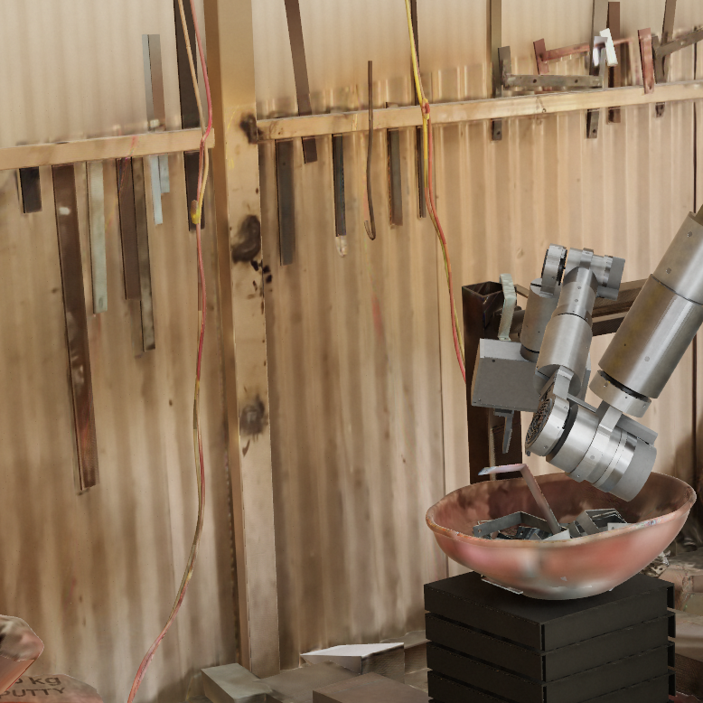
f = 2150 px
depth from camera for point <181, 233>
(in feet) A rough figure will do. About 12 ft.
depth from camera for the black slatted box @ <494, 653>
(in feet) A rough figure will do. About 10 ft.
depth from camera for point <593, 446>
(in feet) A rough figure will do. About 8 ft.
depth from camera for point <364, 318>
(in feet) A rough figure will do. About 13 ft.
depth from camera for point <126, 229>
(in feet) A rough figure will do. About 12 ft.
